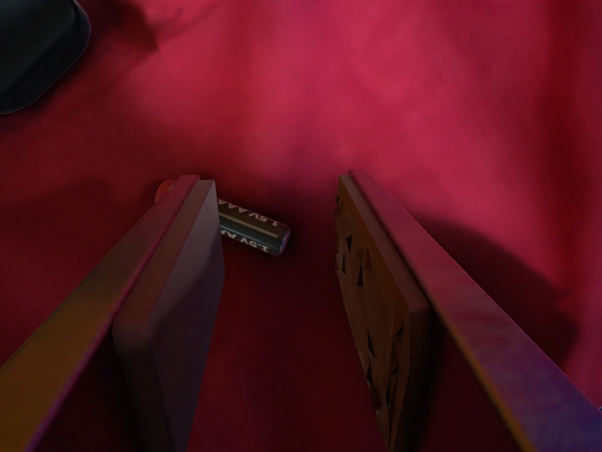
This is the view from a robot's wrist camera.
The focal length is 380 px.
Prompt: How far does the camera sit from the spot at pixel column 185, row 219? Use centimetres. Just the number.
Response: 5.4

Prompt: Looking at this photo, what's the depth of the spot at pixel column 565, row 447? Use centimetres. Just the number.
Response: 2.2

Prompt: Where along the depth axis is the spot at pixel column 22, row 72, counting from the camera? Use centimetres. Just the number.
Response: 11.7

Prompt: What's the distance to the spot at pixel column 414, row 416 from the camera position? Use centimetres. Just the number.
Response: 4.0

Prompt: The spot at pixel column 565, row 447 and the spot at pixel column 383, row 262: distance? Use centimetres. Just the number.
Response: 2.4

